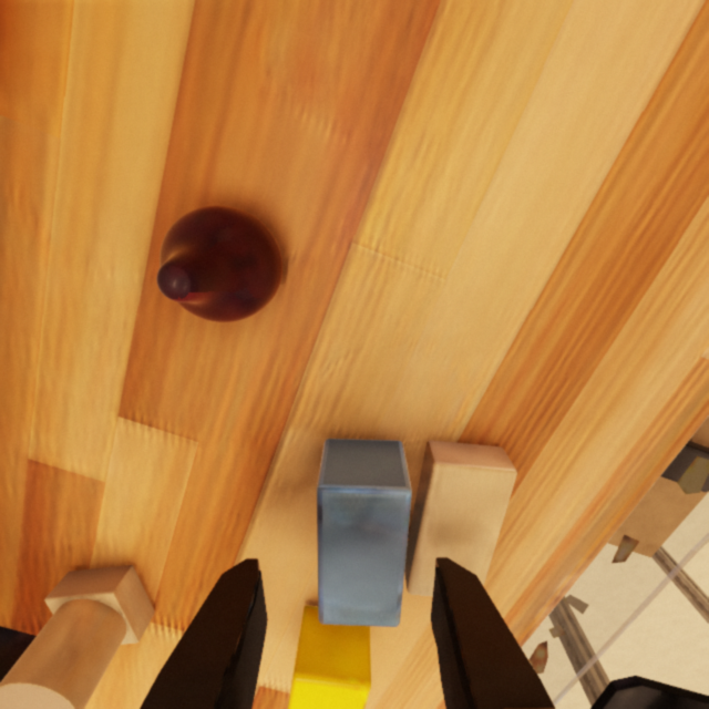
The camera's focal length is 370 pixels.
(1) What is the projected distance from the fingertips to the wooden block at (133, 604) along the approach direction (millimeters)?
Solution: 31
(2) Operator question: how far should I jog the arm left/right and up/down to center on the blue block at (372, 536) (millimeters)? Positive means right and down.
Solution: (7, -12)
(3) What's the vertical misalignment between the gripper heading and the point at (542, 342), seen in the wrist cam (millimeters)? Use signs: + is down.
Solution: -68
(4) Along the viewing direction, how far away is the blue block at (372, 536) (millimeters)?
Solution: 119
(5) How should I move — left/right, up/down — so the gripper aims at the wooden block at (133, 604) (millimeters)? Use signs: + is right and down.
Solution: (-93, 48)
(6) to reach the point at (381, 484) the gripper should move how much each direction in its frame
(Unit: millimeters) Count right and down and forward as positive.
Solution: (10, -31, 11)
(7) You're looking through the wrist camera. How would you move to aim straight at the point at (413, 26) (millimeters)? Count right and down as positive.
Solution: (17, -154)
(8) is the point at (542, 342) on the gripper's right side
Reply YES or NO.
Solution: YES
